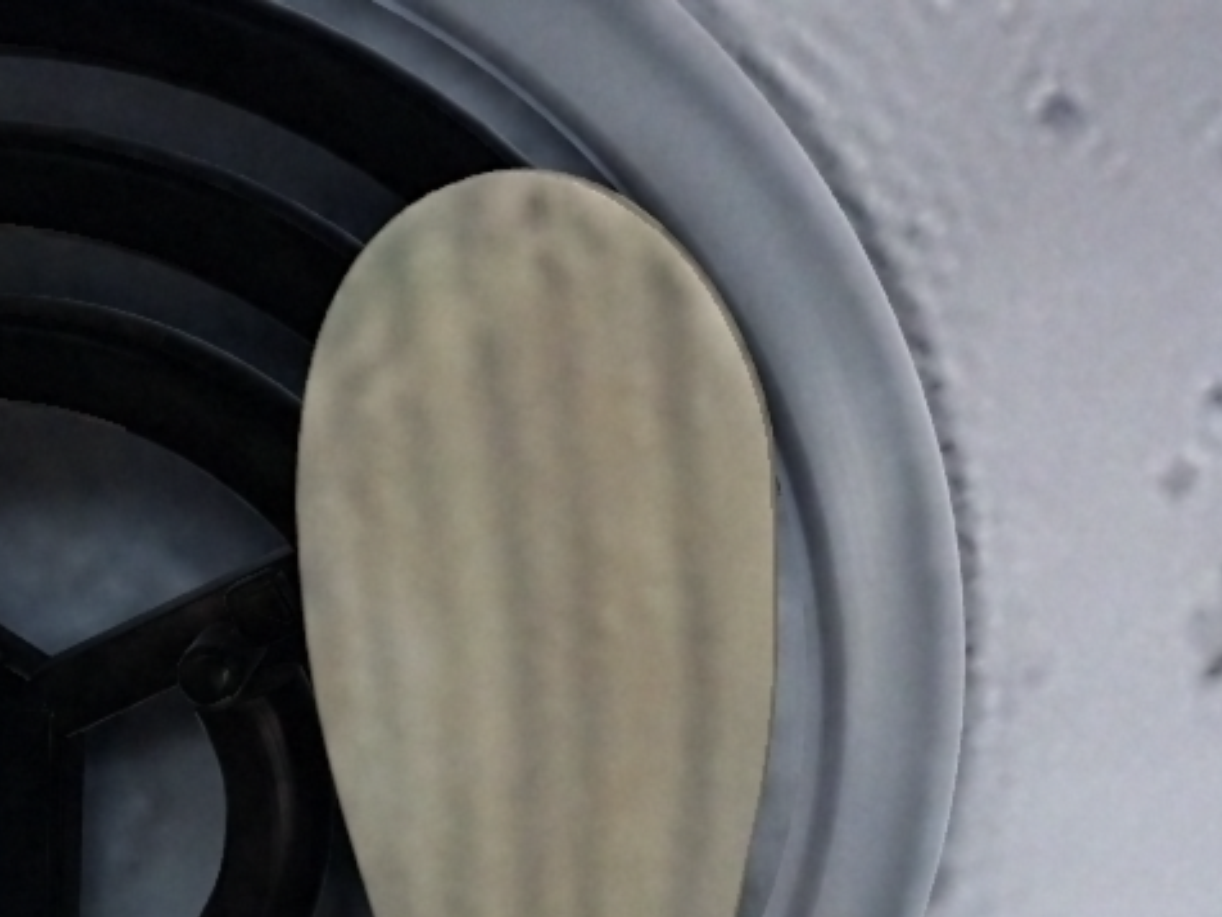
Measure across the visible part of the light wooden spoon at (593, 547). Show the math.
True size ≈ 3.1 cm
Edge pixels: (298, 547), (777, 547)
Size in the image = 777 - 298 = 479 px
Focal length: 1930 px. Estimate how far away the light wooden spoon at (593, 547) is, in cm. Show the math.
Distance = focal length · true size / size in the image = 1930 · 3.1 / 479 = 12.5 cm
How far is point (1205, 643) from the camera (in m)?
0.15
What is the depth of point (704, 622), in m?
0.12
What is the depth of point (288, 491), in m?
0.12
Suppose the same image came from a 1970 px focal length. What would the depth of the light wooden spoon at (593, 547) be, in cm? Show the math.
Distance = focal length · true size / size in the image = 1970 · 3.1 / 479 = 12.7 cm
